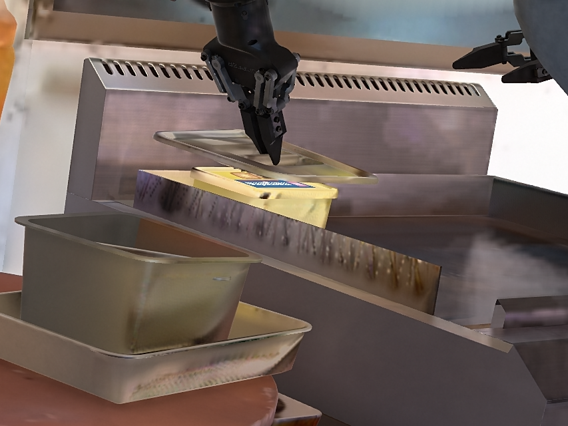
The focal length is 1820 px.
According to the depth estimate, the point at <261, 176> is 1.62 m from the camera.
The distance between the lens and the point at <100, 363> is 1.41 m.
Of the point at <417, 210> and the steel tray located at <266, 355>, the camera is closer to the steel tray located at <266, 355>.
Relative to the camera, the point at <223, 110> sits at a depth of 1.95 m.
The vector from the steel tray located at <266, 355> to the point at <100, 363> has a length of 0.19 m.
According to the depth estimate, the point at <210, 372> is 1.49 m from the camera.
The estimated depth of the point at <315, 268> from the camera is 1.66 m.
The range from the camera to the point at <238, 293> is 1.52 m.
